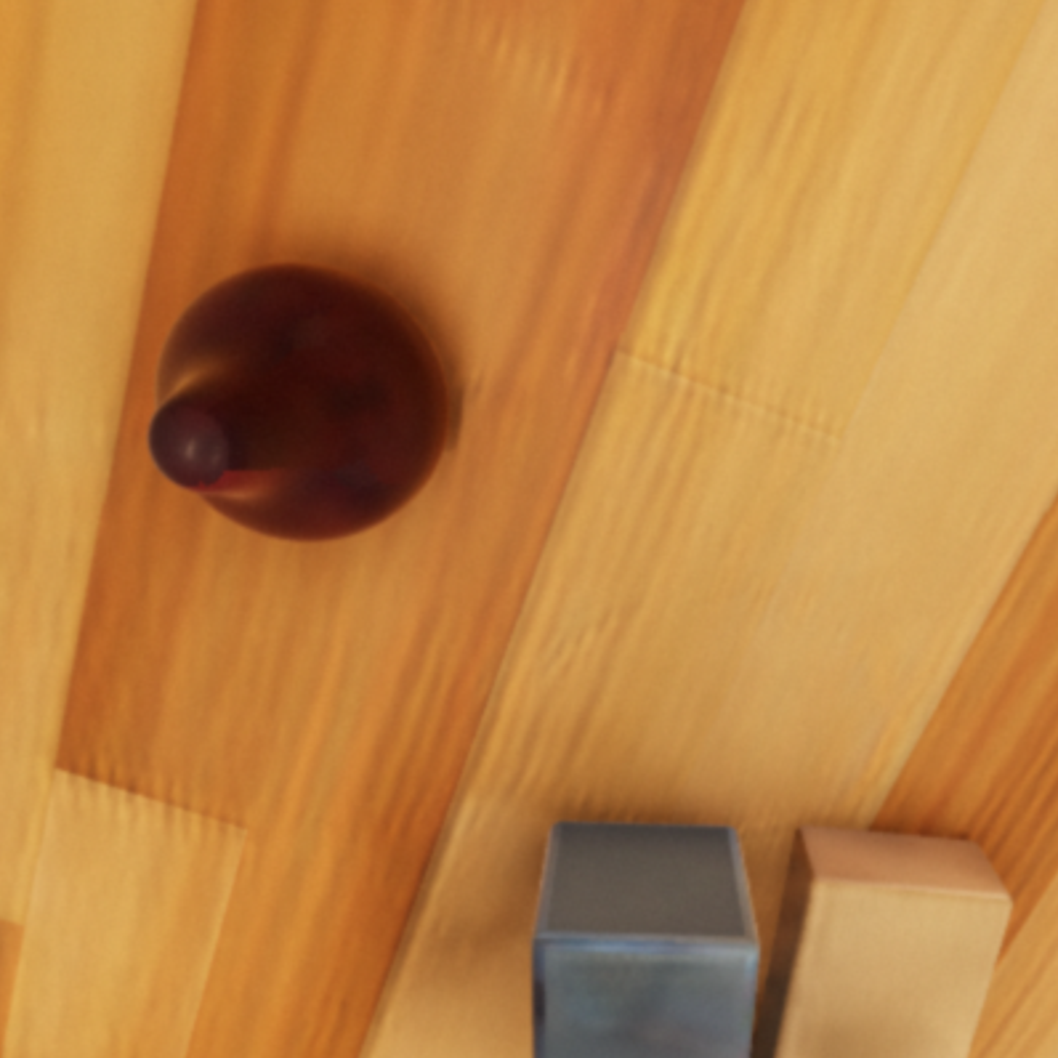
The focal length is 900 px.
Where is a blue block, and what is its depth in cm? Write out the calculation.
Pixel: (665, 1056)
Edges: (531, 1047), (752, 1047)
Span in pixels = 752 - 531 = 221 px
Real span ≈ 2.9 cm
Depth = focal length × real span / span in pixels = 900 × 2.9 / 221 = 11.8 cm
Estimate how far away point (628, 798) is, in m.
0.139
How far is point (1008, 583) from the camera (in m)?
0.126
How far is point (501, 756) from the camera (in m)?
0.137
